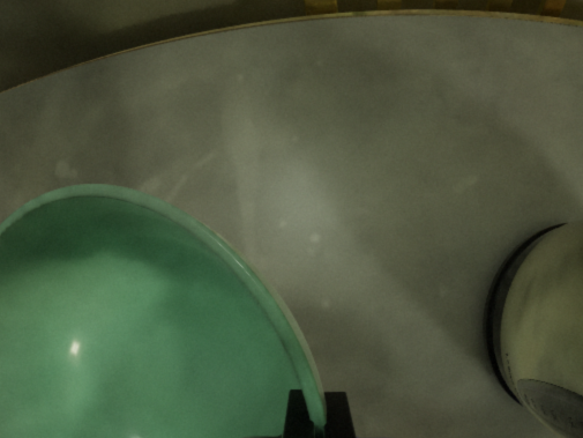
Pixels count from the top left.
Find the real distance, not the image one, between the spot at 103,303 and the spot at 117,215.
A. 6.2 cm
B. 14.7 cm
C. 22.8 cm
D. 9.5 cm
A.
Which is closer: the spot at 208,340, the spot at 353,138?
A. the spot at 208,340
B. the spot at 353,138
A.
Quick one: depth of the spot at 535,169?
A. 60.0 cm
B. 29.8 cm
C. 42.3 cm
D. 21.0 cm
B.
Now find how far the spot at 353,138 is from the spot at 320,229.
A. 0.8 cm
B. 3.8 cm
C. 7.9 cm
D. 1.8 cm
C.
